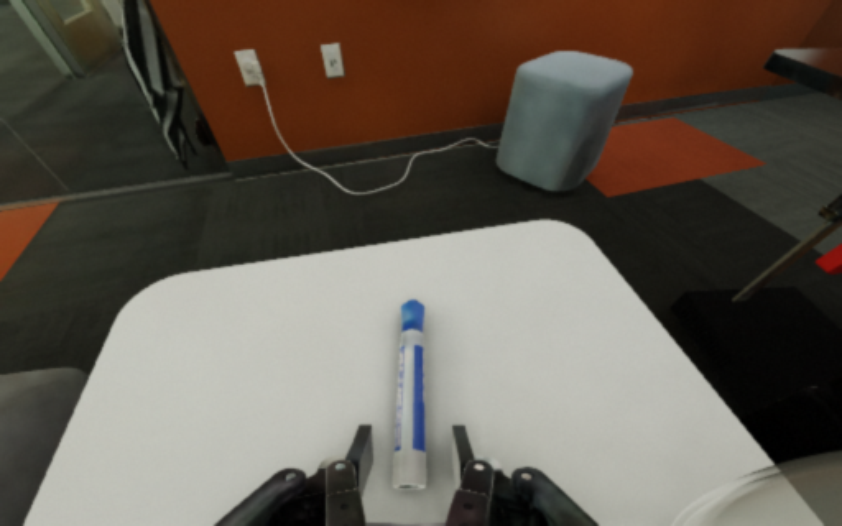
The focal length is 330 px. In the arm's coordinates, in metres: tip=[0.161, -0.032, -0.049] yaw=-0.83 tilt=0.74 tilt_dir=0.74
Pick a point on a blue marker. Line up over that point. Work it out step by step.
Blue marker: at (413, 408)
Going straight down, the gripper lands at: (412, 446)
Error right in the picture ~ 0.001 m
Error up in the picture ~ 0.016 m
Picture right, in the arm's axes = (cos(yaw), sin(yaw)) = (cos(-0.83), sin(-0.83)) = (0.675, -0.738)
Picture up, in the arm's axes = (-sin(yaw), cos(yaw)) = (0.738, 0.675)
Move = error right * picture right + error up * picture up = 0.001 * (0.675, -0.738) + 0.016 * (0.738, 0.675) = (0.012, 0.010) m
Target = tip + move = (0.161, -0.032) + (0.012, 0.010) = (0.173, -0.022) m
Length of the move = sqrt(0.012**2 + 0.010**2) = 0.016 m
Lined up to begin with (within 0.02 m)? 0.016 < 0.02, so yes
